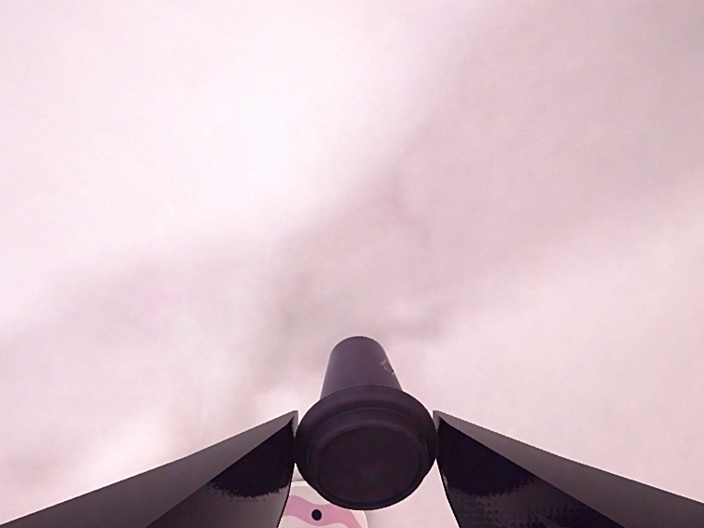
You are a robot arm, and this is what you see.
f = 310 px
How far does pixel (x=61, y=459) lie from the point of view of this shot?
about 151 mm
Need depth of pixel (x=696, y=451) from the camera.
about 177 mm
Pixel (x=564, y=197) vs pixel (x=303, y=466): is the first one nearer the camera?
no
